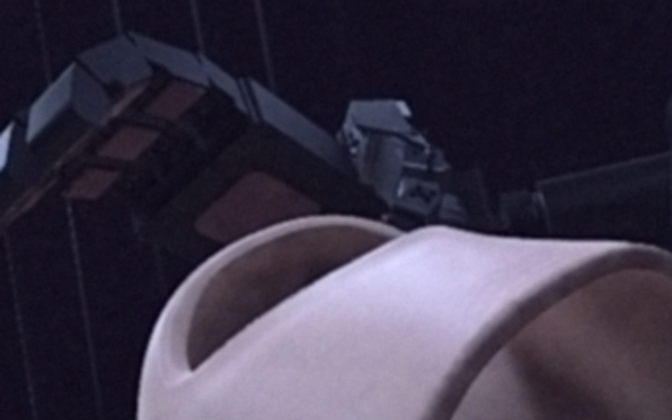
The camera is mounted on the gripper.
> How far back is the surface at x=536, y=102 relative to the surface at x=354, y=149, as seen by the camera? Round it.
My estimate is 3 ft.
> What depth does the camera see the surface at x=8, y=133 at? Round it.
About 1 ft from the camera.
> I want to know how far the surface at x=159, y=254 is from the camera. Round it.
Depth: 6 ft.
